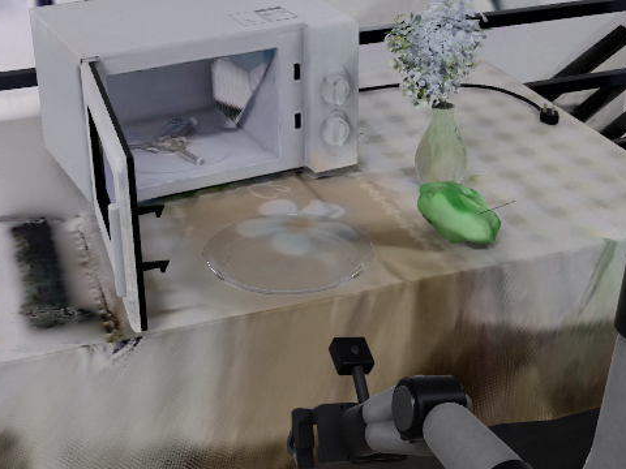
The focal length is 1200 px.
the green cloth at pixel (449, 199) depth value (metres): 1.74
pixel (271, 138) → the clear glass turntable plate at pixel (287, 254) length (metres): 0.30
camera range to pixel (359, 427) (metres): 1.31
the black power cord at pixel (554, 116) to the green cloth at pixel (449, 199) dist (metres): 0.53
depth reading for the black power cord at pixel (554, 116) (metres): 2.18
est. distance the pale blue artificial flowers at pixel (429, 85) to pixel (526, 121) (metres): 0.39
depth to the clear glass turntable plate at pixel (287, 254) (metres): 1.73
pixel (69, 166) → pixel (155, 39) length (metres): 0.27
